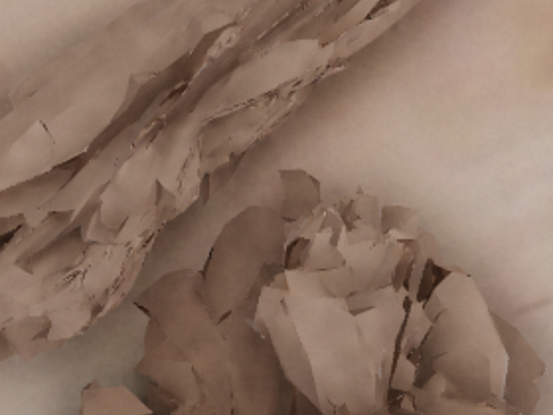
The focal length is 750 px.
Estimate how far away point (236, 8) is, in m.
0.100
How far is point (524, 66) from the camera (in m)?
0.121
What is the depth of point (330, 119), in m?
0.121
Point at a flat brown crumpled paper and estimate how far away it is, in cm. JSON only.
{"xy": [76, 248], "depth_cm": 9.9}
